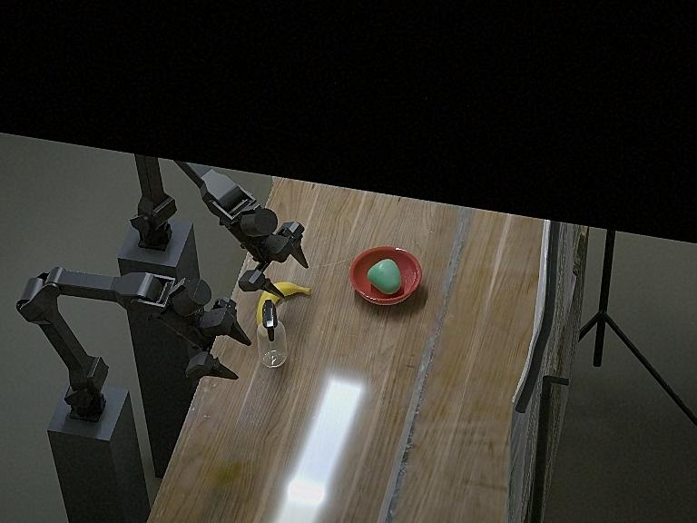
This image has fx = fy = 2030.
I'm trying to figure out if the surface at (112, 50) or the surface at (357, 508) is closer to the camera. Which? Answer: The surface at (112, 50) is nearer.
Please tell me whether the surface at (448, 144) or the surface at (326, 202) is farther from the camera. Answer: It's the surface at (326, 202).
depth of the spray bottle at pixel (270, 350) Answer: Its depth is about 437 centimeters.
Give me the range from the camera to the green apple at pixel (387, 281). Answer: 451 centimeters or so.
